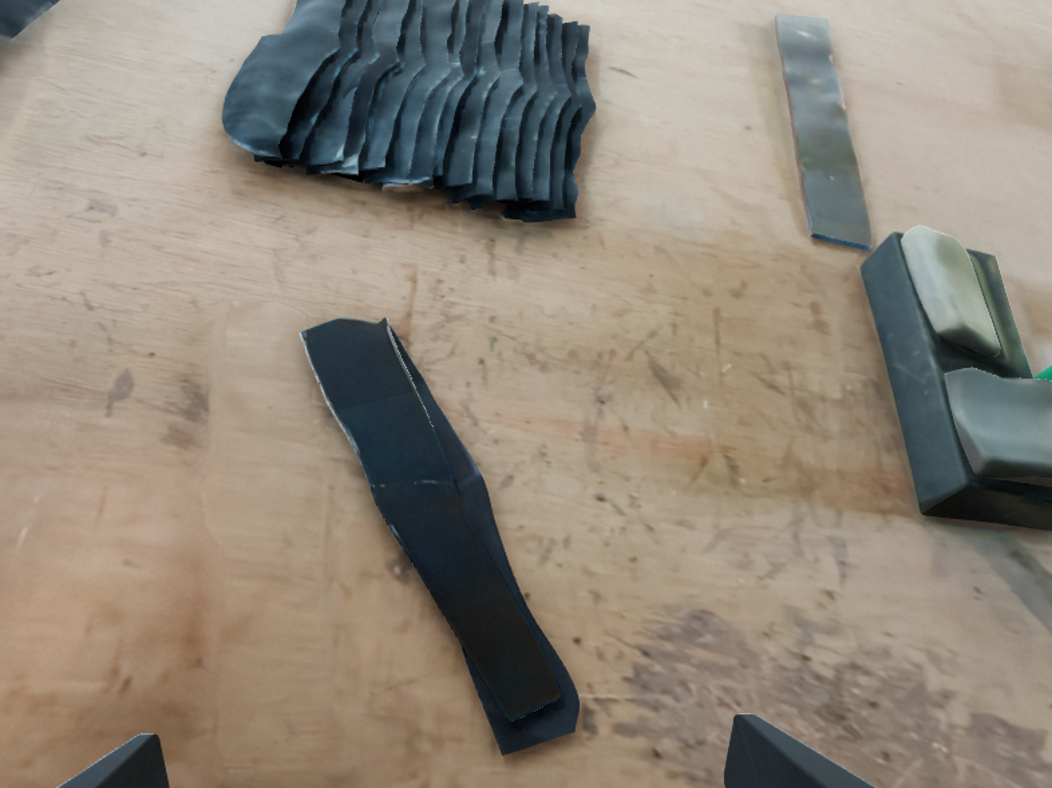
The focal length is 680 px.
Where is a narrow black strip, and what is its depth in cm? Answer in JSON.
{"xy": [466, 601], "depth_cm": 27.5}
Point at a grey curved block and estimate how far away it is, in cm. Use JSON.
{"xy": [1001, 431], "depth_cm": 32.5}
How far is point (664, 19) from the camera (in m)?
0.535
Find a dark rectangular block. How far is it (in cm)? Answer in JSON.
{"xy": [937, 470], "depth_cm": 33.7}
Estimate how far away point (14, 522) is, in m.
0.265
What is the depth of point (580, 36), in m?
0.486
